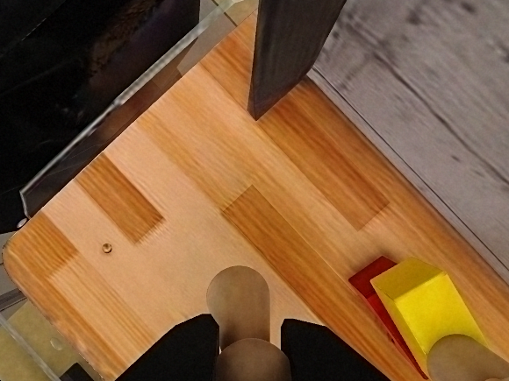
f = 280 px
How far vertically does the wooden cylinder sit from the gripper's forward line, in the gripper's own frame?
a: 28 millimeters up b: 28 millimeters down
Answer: b
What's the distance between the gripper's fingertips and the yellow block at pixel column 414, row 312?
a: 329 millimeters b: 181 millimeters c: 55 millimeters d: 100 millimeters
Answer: d
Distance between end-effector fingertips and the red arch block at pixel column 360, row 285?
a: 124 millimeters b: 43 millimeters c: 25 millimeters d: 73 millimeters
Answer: a
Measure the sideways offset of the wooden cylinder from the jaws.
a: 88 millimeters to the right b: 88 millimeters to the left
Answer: a
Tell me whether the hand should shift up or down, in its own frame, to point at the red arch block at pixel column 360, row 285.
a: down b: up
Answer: a
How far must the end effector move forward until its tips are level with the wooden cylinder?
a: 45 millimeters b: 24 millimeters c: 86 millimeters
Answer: a
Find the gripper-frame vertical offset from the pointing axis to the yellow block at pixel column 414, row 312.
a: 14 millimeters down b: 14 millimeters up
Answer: a
